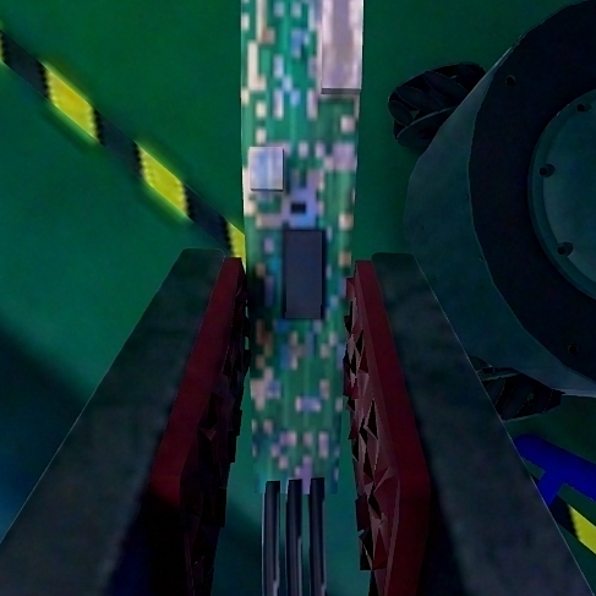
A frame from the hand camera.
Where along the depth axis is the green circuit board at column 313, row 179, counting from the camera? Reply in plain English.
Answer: The green circuit board at column 313, row 179 lies at roughly 2.9 in from the camera.
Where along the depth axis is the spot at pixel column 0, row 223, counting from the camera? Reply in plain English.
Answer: The spot at pixel column 0, row 223 lies at roughly 31.9 in from the camera.
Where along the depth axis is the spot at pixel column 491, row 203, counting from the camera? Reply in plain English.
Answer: The spot at pixel column 491, row 203 lies at roughly 24.3 in from the camera.
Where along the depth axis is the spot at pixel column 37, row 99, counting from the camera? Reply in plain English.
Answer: The spot at pixel column 37, row 99 lies at roughly 33.0 in from the camera.
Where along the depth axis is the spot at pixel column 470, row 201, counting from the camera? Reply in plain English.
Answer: The spot at pixel column 470, row 201 lies at roughly 24.2 in from the camera.
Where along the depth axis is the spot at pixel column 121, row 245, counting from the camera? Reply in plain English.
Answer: The spot at pixel column 121, row 245 lies at roughly 32.7 in from the camera.
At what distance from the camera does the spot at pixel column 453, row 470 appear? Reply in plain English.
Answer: The estimated depth of the spot at pixel column 453, row 470 from the camera is 1.4 in.
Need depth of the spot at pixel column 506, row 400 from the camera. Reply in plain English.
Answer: From where the picture was taken, the spot at pixel column 506, row 400 is about 28.8 in away.
